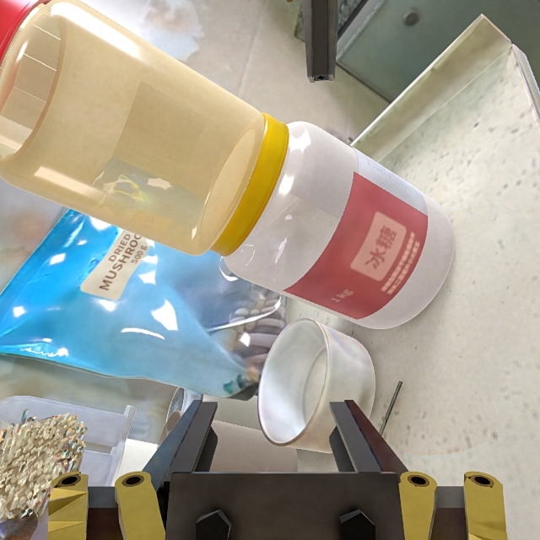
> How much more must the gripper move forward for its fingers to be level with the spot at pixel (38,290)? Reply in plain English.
Something like 25.7 cm.
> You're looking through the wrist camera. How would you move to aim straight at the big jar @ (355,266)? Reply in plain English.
Jog 6.2 cm right and 7.5 cm up.
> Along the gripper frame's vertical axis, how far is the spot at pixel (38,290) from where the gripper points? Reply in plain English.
4.4 cm up in the wrist view.
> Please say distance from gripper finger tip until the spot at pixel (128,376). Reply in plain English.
28.3 cm.
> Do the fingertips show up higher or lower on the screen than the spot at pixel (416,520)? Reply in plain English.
In the picture, the fingertips appear higher than the spot at pixel (416,520).
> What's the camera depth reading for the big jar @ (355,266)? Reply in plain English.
The camera is 28.1 cm from the big jar @ (355,266).
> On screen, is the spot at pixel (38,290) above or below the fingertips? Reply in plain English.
The spot at pixel (38,290) appears above the fingertips in the image.
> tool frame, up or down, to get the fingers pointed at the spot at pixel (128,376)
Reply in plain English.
In the gripper's own frame, pointing straight at the spot at pixel (128,376) requires the gripper to move down.
